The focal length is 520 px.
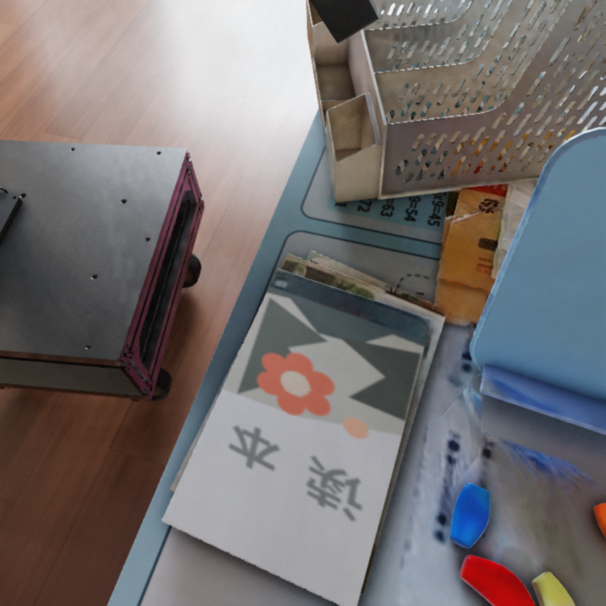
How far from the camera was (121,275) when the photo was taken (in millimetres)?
965

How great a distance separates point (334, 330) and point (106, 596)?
0.921 m

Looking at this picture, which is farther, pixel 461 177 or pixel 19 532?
pixel 19 532

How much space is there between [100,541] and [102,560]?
38mm

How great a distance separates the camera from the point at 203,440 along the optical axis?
42.5 cm

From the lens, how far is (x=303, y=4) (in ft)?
7.128

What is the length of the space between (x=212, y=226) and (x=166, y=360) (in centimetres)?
44.4

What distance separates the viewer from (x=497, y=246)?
53.2 cm

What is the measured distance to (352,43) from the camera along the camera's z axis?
0.649m

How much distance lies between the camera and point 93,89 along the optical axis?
193.4cm

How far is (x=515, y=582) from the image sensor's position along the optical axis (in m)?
0.368

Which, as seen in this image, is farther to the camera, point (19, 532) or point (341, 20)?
point (19, 532)

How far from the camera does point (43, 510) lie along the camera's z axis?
1152 mm

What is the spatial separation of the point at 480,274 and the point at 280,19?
77.97 inches

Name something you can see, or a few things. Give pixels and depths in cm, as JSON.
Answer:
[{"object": "slotted divider", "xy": [386, 87], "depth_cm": 55.3}, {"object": "perforated side panel", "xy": [402, 150], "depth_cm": 52.5}, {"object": "slotted plastic rack", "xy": [350, 100], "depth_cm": 56.2}, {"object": "red toy", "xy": [506, 588], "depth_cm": 36.6}, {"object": "small blue block", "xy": [474, 508], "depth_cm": 39.5}]

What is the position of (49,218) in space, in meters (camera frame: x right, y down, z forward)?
(-0.510, -0.169, 1.047)

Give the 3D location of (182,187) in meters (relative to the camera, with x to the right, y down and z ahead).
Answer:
(-0.260, -0.250, 1.125)
